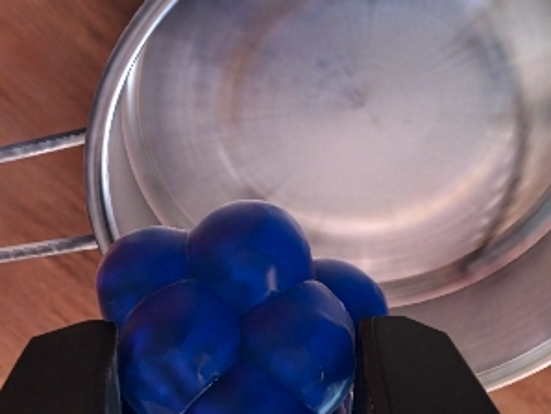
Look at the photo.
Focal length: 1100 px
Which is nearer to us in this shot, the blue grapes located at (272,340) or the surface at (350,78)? The nearer one is the blue grapes located at (272,340).
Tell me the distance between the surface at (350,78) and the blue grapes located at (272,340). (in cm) roughly 7.2 centimeters
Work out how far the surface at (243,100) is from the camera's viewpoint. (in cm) 20.2 centimeters.
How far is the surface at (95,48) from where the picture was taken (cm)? The depth is 19.8 centimeters.
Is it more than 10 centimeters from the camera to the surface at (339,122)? Yes.
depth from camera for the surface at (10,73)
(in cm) Somewhere near 19.9 centimeters.
